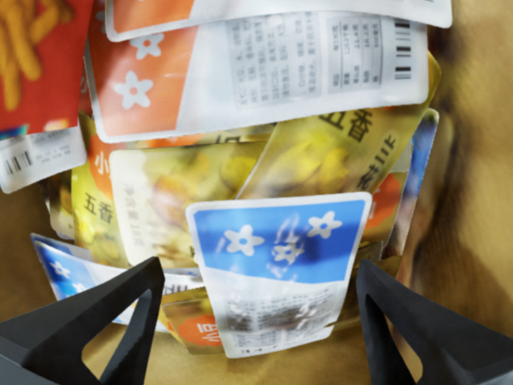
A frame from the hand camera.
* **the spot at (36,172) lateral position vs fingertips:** Left 108 millimeters.
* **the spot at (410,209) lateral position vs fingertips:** Right 74 millimeters.
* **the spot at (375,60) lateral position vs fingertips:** Right 41 millimeters.
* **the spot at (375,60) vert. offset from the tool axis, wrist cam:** Up 83 millimeters.
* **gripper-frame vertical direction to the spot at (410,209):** Up.
